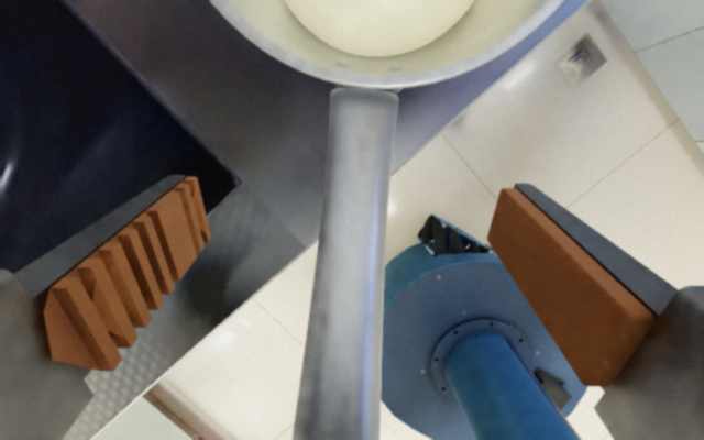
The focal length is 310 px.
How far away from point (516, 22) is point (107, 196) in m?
0.251

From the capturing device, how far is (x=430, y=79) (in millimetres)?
126

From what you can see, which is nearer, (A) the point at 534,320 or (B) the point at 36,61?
(B) the point at 36,61

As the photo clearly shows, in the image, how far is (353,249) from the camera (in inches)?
3.86

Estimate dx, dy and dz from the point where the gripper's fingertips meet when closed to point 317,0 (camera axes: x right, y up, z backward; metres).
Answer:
(-0.019, 0.120, -0.100)

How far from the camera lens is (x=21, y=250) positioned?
0.216m

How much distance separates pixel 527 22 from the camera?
122 millimetres

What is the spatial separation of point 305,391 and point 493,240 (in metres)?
0.062

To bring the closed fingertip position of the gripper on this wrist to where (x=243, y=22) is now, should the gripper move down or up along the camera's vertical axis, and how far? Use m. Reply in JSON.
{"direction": "up", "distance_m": 0.076}

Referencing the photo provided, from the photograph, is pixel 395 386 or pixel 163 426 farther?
pixel 163 426

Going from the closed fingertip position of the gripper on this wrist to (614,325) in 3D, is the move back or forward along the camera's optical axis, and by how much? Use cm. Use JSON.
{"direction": "back", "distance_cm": 3.5}

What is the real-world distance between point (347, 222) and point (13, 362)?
0.078m

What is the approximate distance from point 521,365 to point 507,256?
0.741m

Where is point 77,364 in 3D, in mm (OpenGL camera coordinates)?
(-37, -19, -42)

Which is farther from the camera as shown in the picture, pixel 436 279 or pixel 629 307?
pixel 436 279

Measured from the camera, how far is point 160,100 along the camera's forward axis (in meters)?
0.194

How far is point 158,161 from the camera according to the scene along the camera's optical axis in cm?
20.1

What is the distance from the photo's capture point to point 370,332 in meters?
0.089

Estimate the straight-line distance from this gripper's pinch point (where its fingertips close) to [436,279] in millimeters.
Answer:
715

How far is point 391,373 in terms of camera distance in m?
0.800

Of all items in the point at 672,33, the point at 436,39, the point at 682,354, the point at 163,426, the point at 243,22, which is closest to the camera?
the point at 682,354

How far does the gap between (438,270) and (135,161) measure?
65.7 centimetres

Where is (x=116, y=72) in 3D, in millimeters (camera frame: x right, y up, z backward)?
(-144, 90, -191)

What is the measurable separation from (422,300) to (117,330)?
760mm

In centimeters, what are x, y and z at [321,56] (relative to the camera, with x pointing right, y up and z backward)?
(-1.4, 7.7, -14.7)

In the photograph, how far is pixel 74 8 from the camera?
185mm

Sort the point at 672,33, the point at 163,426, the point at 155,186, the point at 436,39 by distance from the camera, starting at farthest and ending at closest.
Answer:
the point at 163,426 > the point at 672,33 > the point at 436,39 > the point at 155,186
